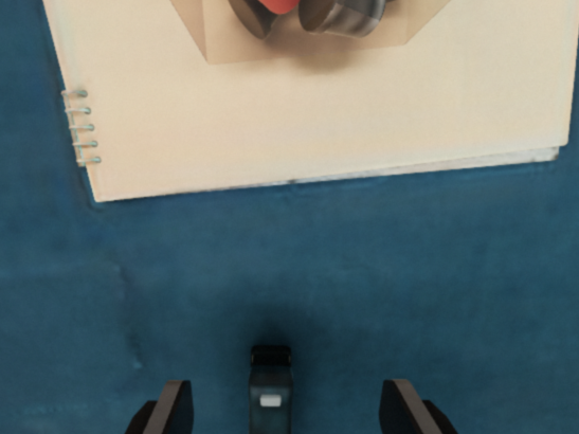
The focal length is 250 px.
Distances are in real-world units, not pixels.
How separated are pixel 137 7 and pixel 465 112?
19.8 centimetres

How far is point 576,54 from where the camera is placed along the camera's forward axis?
0.155m

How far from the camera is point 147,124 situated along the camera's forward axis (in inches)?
5.59

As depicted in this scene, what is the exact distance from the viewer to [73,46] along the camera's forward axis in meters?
0.131

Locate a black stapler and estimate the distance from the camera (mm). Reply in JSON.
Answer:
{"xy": [275, 428], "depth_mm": 145}

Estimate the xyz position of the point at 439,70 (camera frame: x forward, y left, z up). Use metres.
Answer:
(0.151, -0.084, 0.084)

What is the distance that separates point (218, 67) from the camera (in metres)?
0.140

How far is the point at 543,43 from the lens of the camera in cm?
15.3

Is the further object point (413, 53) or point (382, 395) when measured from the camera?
point (413, 53)

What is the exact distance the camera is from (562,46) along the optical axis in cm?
15.4

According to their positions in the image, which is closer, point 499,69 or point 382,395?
point 382,395

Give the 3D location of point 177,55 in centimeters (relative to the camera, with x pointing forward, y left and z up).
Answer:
(13.7, 6.6, 9.3)

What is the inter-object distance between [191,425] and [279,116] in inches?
5.87

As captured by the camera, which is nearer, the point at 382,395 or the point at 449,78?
the point at 382,395

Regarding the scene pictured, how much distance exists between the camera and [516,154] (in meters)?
0.170

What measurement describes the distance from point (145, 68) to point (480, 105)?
7.74 inches

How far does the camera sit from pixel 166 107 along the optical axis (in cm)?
14.1

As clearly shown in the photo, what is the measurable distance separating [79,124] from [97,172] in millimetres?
29
